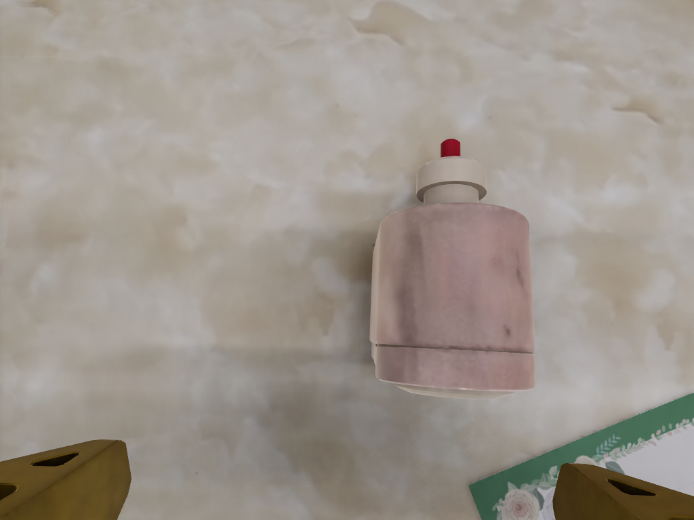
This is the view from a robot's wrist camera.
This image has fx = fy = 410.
Looking at this photo, is pixel x=25, y=48 or the pink container @ x=468, y=289 farther from where the picture was taken?
(a) the pink container @ x=468, y=289 (b) pixel x=25, y=48
b
How far off is pixel x=73, y=480 from whoever took this picture?
(a) 11 cm (b) 7 cm
b
What is the true 3D distance from the pink container @ x=468, y=289 to pixel x=55, y=30?
(a) 29 cm (b) 58 cm
a
depth of pixel x=308, y=129
(a) 24 cm (b) 36 cm (c) 87 cm (d) 56 cm
a
Guess how far pixel x=308, y=469 is from the lens.
(a) 176 cm (b) 42 cm (c) 20 cm (d) 85 cm
c
Using depth, how far is pixel x=576, y=469 from pixel x=308, y=129?
(a) 21 cm (b) 38 cm
a
